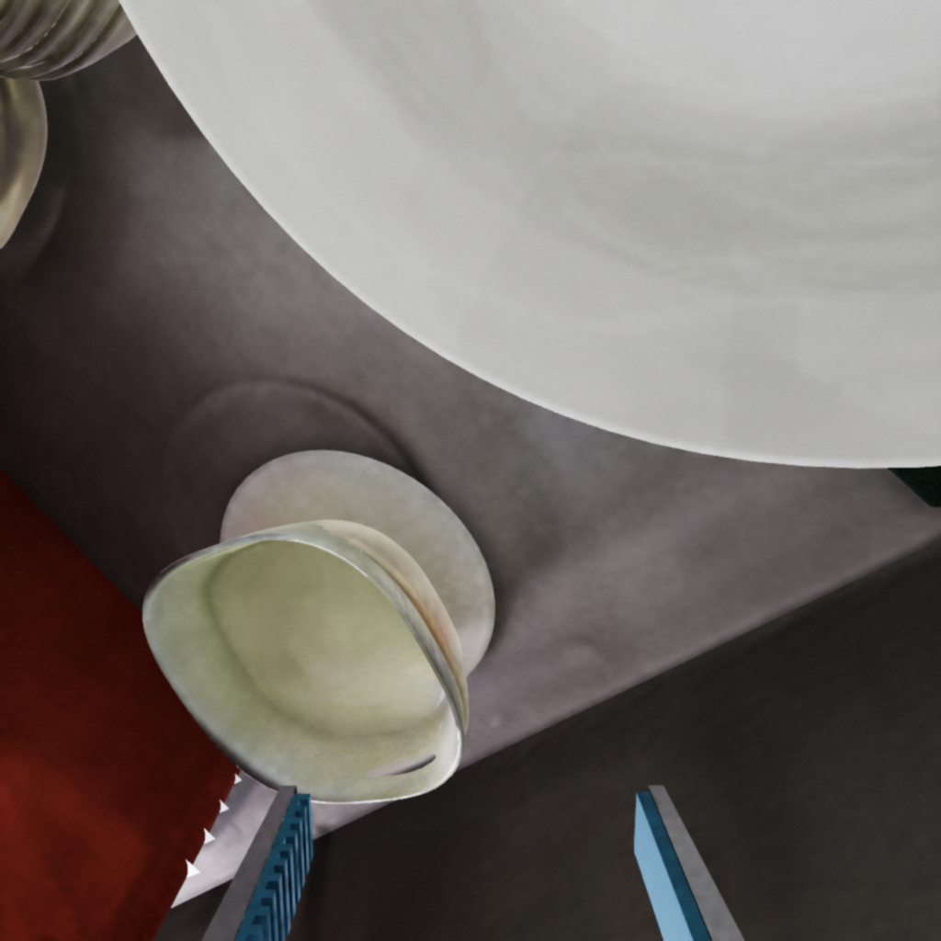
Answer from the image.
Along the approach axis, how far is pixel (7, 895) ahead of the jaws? 9.5 centimeters
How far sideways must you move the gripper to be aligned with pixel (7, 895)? Left by 18.6 centimeters
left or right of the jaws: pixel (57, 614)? Left
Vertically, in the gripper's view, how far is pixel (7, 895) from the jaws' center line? Down by 10.6 centimeters
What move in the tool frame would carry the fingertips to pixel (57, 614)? Left by 21.8 centimeters / down by 2.7 centimeters / forward by 19.4 centimeters
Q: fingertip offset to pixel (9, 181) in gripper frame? Left by 17.1 centimeters / up by 17.1 centimeters / forward by 12.2 centimeters
